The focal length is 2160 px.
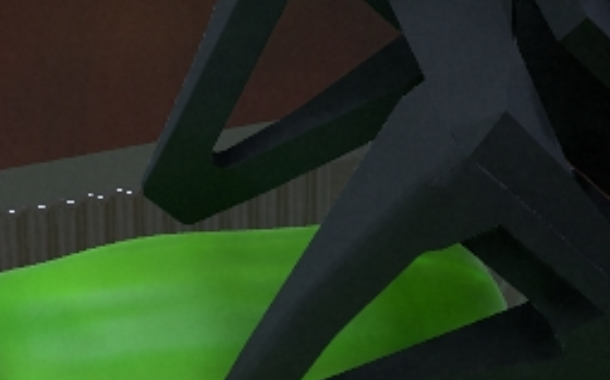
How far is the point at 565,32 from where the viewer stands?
329 mm

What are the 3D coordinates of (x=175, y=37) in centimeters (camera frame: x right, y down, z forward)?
(-3.6, -4.3, 60.4)

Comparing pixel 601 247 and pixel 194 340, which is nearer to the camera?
pixel 601 247

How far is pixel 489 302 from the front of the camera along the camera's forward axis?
41.1cm

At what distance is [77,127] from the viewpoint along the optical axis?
570mm

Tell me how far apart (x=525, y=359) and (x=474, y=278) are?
4.1 cm

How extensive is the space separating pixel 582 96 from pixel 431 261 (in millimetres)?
43

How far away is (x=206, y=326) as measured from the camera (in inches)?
15.31

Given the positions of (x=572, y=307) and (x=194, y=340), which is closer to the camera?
(x=572, y=307)

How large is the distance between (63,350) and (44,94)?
0.674 ft

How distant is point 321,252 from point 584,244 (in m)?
0.043

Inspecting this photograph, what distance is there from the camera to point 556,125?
0.391 metres

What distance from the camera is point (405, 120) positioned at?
1.132 feet

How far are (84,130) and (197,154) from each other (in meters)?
0.144

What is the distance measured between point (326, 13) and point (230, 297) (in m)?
0.235

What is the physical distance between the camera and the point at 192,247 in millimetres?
401

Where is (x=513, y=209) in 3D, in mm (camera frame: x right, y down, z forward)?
(33, 3, 341)

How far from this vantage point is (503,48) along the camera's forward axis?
1.130ft

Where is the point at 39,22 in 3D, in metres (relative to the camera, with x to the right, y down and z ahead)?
(-0.075, -0.047, 0.606)

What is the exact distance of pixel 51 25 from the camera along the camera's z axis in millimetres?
606
